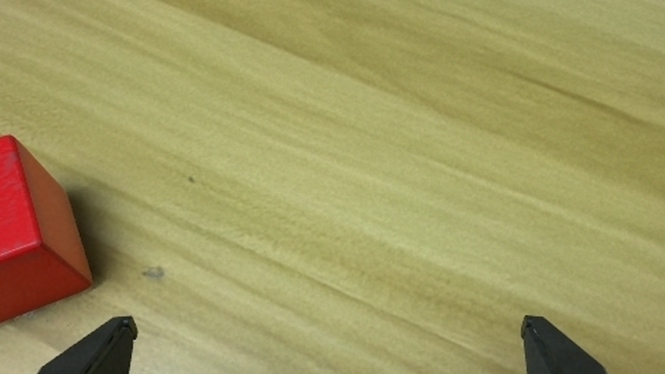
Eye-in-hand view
Input: right of the claw: the red block? Write 1 for yes and 0 for no.
Output: 0
Input: I need to line up with the point at (87, 284). How far sideways?
Output: left 8.5 cm
Input: Would you say the point at (387, 122) is less than 9.4 cm from the gripper's fingertips? Write 1 for yes and 0 for no.
Output: 0
Input: What's the forward offset of the red block from the fingertips along the tool axis?
Output: ~5.0 cm
Input: What's the forward offset of the point at (87, 284) from the fingertips along the tool axis?
Output: ~6.2 cm
